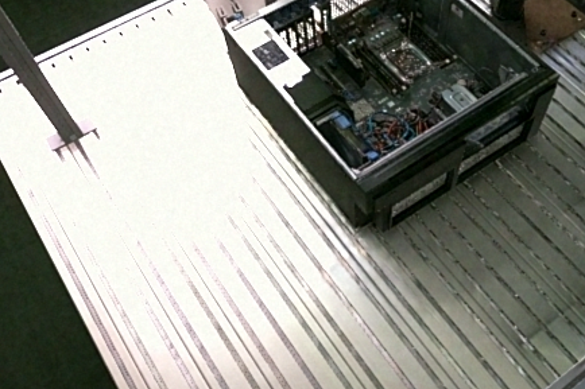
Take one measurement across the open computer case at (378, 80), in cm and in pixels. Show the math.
Actual span ≈ 44.5 cm
Endpoints: (291, 151), (475, 2)
Apparent span = √((475 − 291)² + (151 − 2)²) = 237 px
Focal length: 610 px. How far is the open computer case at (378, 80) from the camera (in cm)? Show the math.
Depth = focal length × actual span / apparent span = 610 × 44.5 / 237 = 114.5 cm
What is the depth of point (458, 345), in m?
0.99
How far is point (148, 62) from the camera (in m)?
1.32
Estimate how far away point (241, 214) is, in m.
1.12
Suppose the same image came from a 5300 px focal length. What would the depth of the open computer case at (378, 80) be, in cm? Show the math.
Depth = focal length × actual span / apparent span = 5300 × 44.5 / 237 = 995.1 cm
